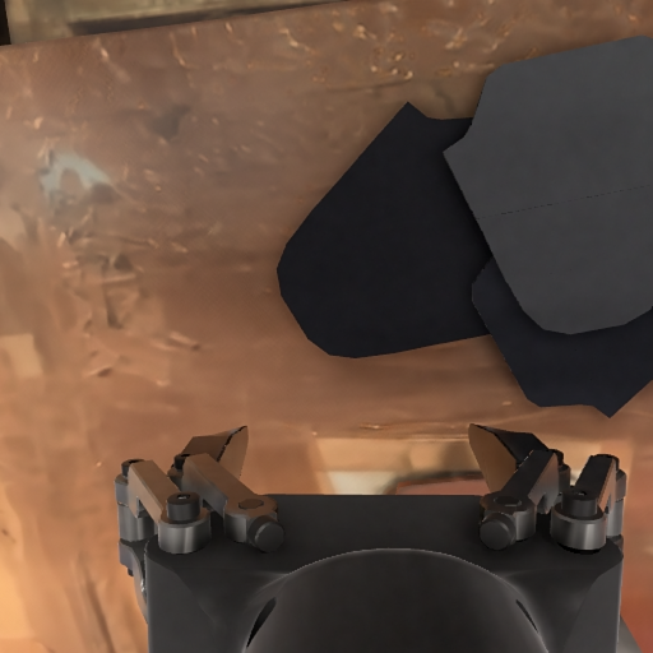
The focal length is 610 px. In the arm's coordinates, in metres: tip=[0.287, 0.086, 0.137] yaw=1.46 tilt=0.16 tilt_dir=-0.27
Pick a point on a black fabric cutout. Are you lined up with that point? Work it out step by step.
Black fabric cutout: at (426, 237)
Spot straight below the gripper: (355, 371)
Error right in the picture ≈ 0.032 m
Error up in the picture ≈ 0.066 m
Picture right, in the arm's axes = (cos(yaw), sin(yaw)) = (cos(1.46), sin(1.46)) = (0.111, 0.994)
Picture up, in the arm's axes = (-sin(yaw), cos(yaw)) = (-0.994, 0.111)
Move = error right × picture right + error up × picture up = 0.032 × (0.111, 0.994) + 0.066 × (-0.994, 0.111) = (-0.062, 0.039) m
New position = tip + move = (0.287, 0.086) + (-0.062, 0.039) = (0.225, 0.125) m
Length of the move = √((-0.062)² + 0.039²) = 0.073 m
Lined up (within 0.02 m)? 0.073 ≥ 0.02, so no
